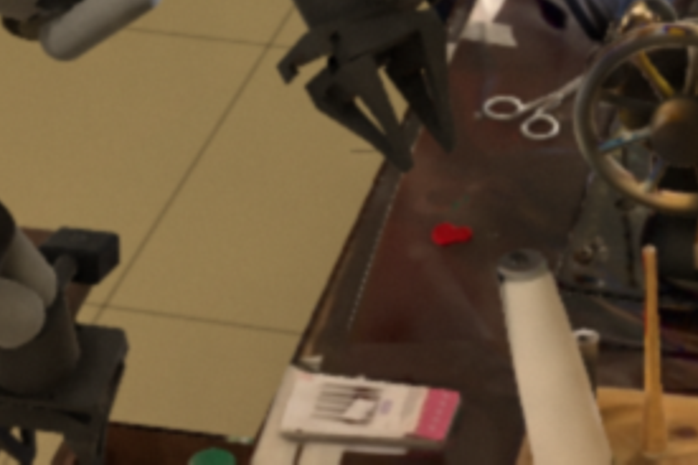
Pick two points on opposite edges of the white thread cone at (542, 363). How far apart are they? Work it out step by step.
Physical size ≈ 3.9 cm
Edge pixels: (515, 372), (578, 352)
Size in pixels = √((578 - 515)² + (372 - 352)²) = 66 px
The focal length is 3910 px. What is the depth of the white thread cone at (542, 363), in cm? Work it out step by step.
Depth = focal length × physical size / size in pixels = 3910 × 3.9 / 66 = 231.0 cm
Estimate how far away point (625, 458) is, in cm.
234.9
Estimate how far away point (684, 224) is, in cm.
249.3
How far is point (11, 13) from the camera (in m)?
2.72
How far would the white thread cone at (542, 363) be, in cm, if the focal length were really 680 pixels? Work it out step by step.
Depth = focal length × physical size / size in pixels = 680 × 3.9 / 66 = 40.2 cm
